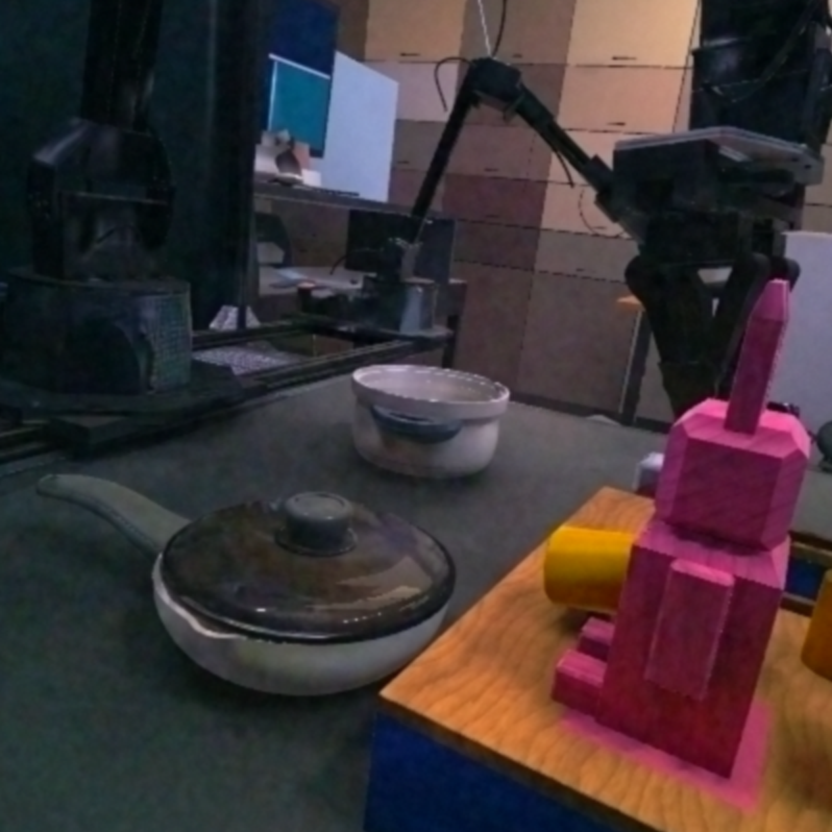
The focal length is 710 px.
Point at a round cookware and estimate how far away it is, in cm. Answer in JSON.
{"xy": [281, 565], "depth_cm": 25.8}
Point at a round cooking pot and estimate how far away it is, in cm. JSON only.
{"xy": [429, 410], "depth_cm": 46.5}
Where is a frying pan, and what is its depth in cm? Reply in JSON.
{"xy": [285, 669], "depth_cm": 23.3}
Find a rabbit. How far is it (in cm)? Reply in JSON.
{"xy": [688, 646], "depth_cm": 16.7}
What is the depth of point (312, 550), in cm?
27.0
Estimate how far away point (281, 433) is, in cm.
55.5
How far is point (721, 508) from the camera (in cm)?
16.4
